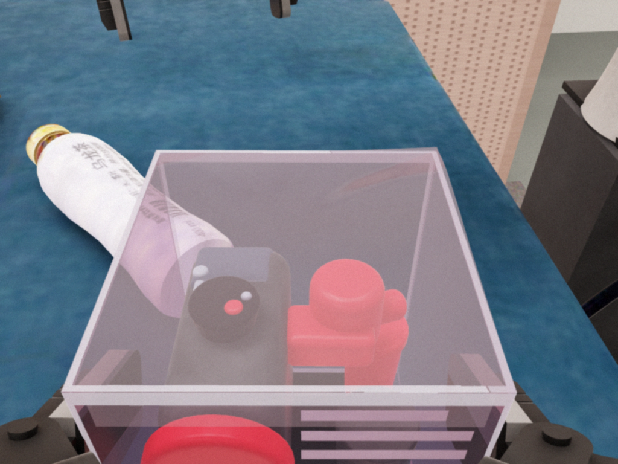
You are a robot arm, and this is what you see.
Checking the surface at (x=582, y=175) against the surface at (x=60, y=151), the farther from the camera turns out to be the surface at (x=582, y=175).
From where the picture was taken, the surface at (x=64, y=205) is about 41.1 cm away.
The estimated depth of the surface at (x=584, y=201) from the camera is 58.8 cm.
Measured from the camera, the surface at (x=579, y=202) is 59.7 cm away.
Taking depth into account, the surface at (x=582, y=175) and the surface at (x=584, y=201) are 2.8 cm apart.
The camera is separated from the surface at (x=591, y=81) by 63.4 cm.
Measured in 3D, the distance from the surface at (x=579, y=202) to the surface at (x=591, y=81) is 14.8 cm.
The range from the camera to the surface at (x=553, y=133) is 64.5 cm.
